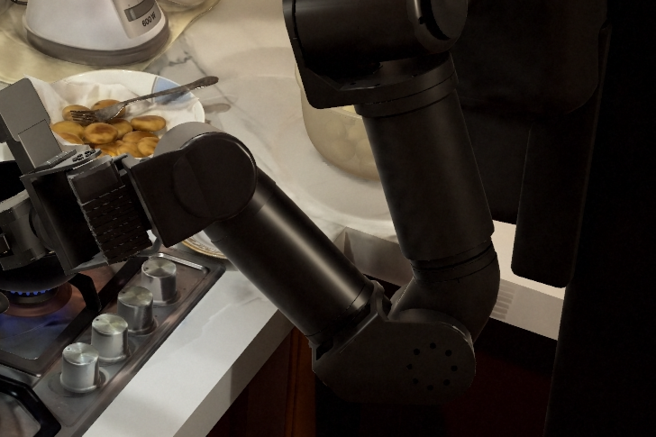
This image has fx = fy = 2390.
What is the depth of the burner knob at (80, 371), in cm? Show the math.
True span ≈ 5.3 cm
Endpoints: (80, 342), (80, 392)
Span in pixels = 392 - 342 = 50 px
Distance = focal length * true span / span in pixels = 2390 * 5.3 / 50 = 253.3 cm
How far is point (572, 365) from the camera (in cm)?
234.8
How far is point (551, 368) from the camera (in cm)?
288.1
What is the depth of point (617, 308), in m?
2.288
